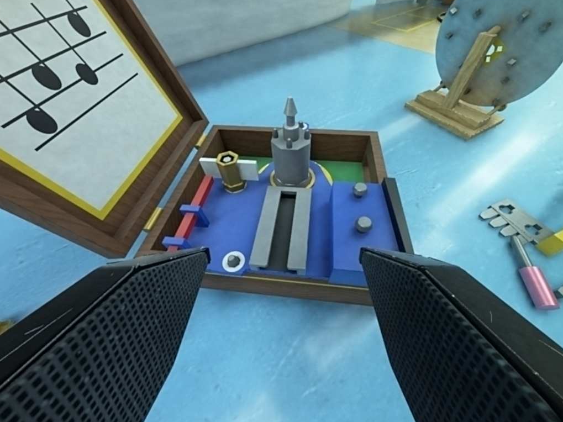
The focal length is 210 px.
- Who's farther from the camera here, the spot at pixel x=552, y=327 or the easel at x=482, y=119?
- The easel at x=482, y=119 lies farther out.
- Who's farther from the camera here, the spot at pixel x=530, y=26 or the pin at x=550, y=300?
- The spot at pixel x=530, y=26 lies farther out.
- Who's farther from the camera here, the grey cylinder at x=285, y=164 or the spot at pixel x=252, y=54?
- The spot at pixel x=252, y=54 lies farther out.
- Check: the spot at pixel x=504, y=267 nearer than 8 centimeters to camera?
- Nope.
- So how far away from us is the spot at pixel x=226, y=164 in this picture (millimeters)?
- Depth: 136 millimeters.
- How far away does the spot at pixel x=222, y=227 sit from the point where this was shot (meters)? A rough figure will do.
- It's about 0.14 meters away.
